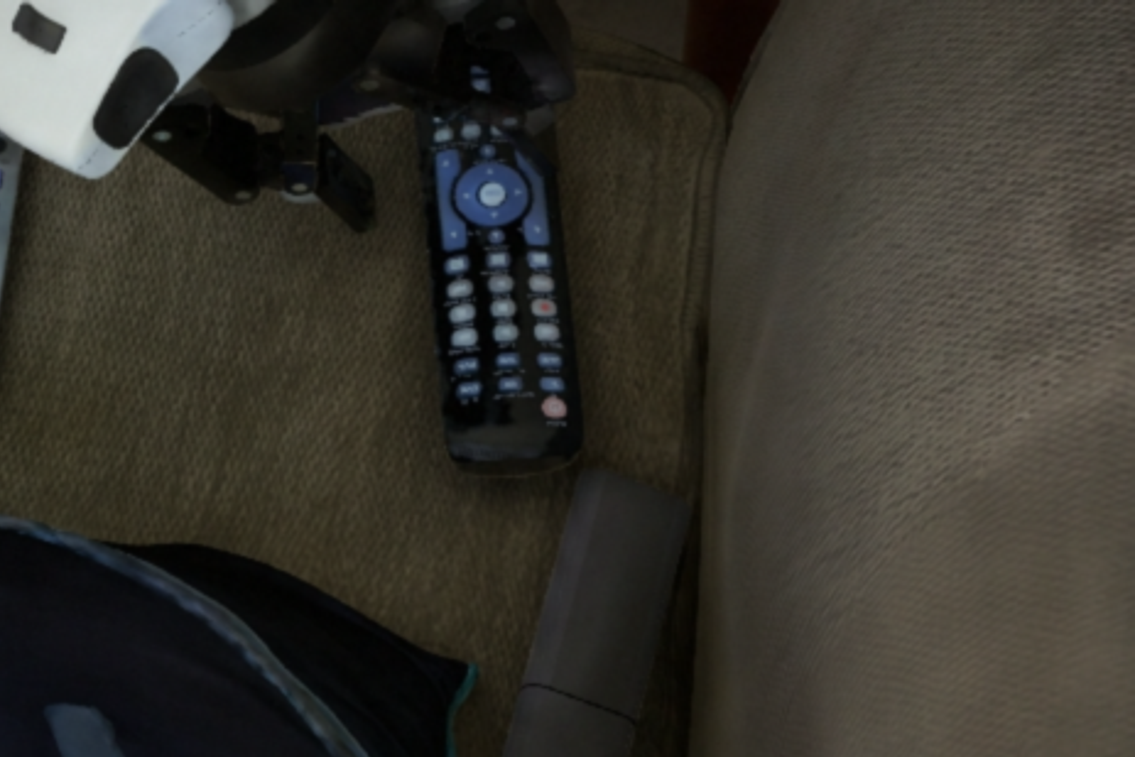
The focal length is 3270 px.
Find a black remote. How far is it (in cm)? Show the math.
Location: (496, 393)
Endpoints: (431, 297), (568, 284)
Size in the image = sqrt((568 - 431)^2 + (297 - 284)^2) = 138 px
Actual size: about 4.7 cm
Depth = focal length * actual size / size in the image = 3270 * 4.7 / 138 = 111.4 cm
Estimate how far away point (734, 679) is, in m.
1.03
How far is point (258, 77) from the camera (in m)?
1.00
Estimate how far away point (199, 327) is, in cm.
114.4
